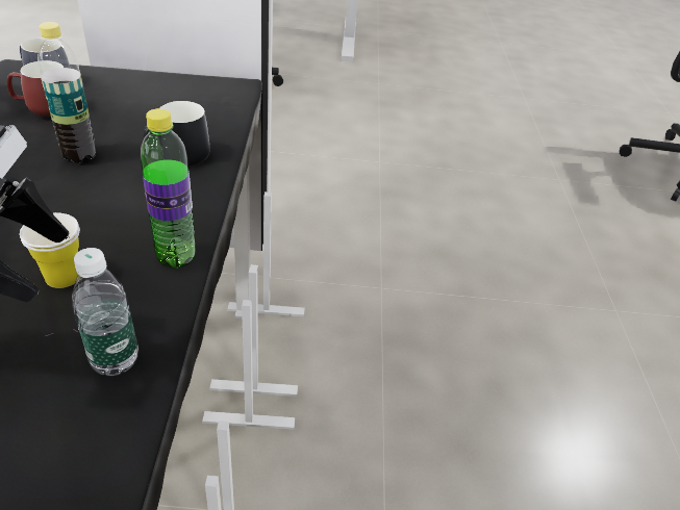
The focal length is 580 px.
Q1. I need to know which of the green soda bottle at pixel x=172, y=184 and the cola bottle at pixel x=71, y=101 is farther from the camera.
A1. the cola bottle

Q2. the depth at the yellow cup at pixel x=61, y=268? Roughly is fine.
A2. ~80 cm

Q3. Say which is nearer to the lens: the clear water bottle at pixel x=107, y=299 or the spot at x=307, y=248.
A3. the clear water bottle at pixel x=107, y=299

